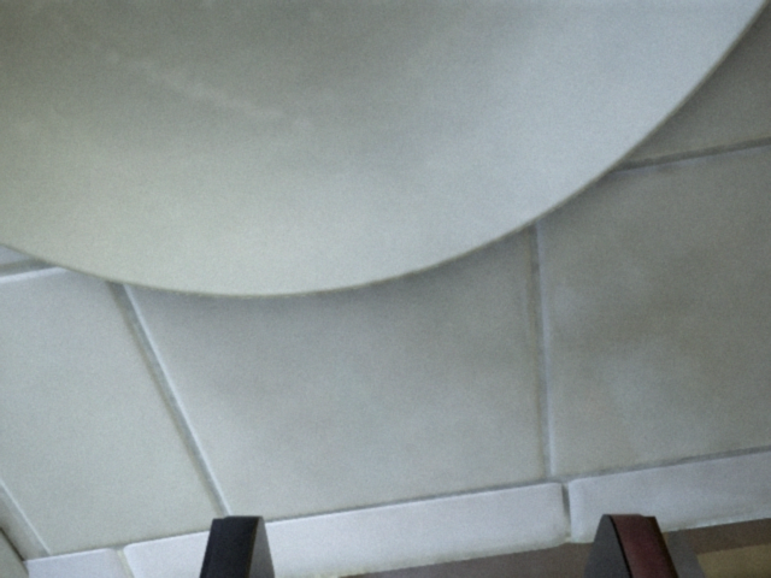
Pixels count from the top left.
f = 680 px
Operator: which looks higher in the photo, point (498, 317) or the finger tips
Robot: Point (498, 317)
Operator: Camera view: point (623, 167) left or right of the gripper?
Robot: right
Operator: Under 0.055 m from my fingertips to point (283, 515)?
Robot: No
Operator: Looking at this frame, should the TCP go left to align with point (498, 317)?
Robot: No
